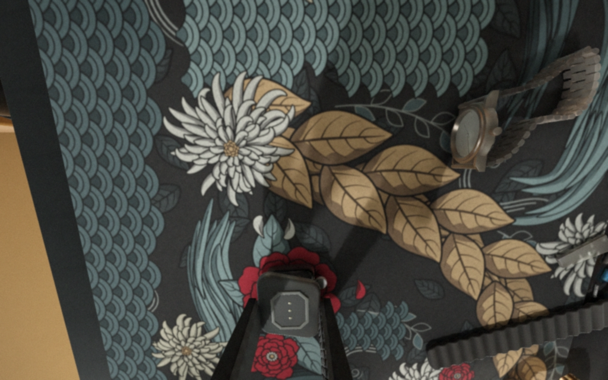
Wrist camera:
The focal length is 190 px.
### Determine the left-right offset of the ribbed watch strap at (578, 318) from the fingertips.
That's 199 millimetres right.

